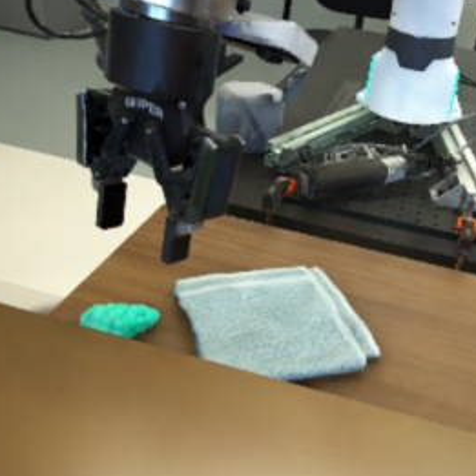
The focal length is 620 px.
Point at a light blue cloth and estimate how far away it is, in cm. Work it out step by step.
Location: (318, 329)
Edges: (193, 333), (357, 317)
Apparent span = √((357 − 193)² + (333 − 317)²) = 165 px
Physical span ≈ 17.4 cm
Distance from the camera = focal length × physical span / apparent span = 620 × 17.4 / 165 = 65.4 cm
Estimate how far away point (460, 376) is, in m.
0.639
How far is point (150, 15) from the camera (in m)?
0.394
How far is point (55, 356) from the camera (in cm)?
41.5
